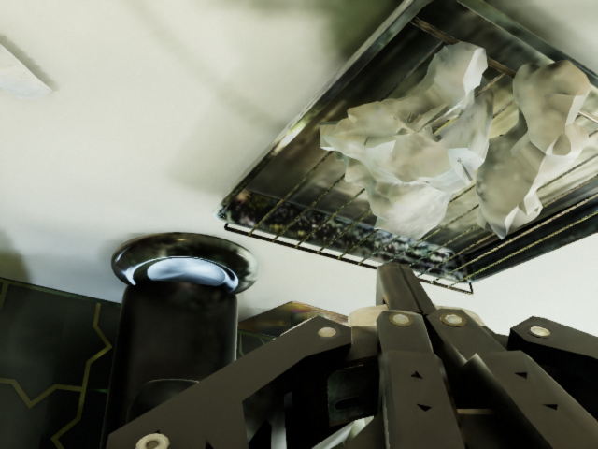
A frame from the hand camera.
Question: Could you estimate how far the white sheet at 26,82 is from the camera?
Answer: 293 millimetres

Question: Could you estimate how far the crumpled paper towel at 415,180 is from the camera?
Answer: 282 millimetres

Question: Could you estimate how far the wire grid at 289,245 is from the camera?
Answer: 443 millimetres

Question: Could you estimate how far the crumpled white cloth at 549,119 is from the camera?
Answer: 266 millimetres

